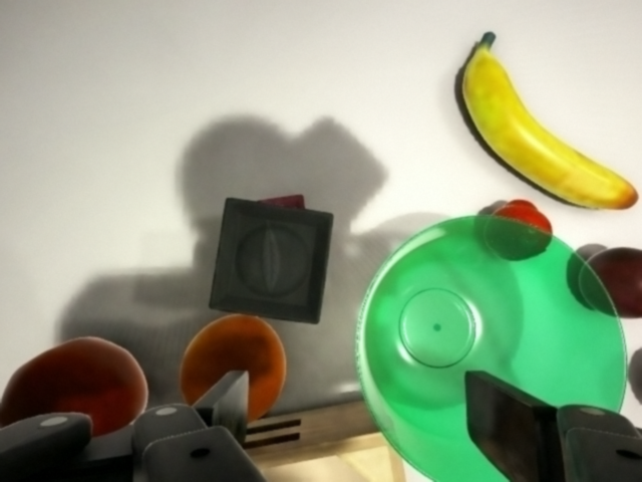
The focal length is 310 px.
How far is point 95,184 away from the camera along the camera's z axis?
10.53 inches

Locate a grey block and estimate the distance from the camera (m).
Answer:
[266,250], 0.155 m

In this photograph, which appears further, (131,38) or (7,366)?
(131,38)

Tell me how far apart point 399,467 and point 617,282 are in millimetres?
200

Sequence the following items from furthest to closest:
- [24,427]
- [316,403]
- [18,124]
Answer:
1. [18,124]
2. [316,403]
3. [24,427]

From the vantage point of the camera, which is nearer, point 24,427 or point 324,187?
point 24,427

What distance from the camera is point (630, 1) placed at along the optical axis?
0.967 ft

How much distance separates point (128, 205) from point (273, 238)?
0.18 metres

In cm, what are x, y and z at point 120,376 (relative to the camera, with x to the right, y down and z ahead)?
(-13.1, 8.8, 20.5)

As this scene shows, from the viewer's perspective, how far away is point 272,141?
0.899 ft

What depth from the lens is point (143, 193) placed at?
0.27 metres

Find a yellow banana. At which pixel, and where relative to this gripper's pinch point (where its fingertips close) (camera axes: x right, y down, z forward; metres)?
[523,153], offset (0.147, -0.125, 0.131)

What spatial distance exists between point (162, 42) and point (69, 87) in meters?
0.09

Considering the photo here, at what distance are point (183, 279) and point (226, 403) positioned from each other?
19.8 cm

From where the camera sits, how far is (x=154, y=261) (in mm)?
260

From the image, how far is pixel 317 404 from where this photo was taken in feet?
0.82

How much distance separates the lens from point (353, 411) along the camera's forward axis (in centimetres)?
23.2

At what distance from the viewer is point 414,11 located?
0.29 meters

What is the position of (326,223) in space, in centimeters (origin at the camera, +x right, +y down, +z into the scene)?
(0.3, -0.9, 15.7)
